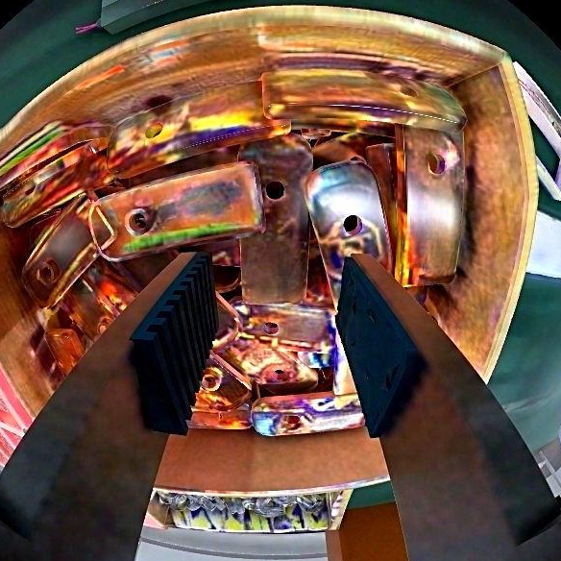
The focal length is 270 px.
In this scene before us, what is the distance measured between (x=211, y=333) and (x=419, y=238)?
70mm

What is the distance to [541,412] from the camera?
19.3 cm

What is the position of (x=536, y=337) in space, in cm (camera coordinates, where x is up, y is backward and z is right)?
(-4.2, -15.2, 22.4)

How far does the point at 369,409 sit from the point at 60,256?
0.121m

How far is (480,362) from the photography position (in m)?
0.071

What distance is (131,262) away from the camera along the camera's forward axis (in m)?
0.096

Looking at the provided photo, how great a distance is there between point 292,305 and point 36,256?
116 mm

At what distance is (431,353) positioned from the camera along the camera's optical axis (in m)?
0.032

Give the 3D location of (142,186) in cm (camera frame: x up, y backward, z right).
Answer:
(3.1, -7.4, -4.3)

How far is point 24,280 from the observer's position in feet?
0.270

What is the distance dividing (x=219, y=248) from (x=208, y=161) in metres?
0.033

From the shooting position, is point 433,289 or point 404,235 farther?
point 433,289

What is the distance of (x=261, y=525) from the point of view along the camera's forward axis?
15.4cm

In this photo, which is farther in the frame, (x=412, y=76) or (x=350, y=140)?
(x=350, y=140)

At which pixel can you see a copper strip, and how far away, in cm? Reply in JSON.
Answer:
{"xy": [199, 214], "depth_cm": 8.3}

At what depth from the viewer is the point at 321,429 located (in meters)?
0.116

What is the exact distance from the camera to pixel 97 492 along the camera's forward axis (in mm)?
18

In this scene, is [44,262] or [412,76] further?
[44,262]
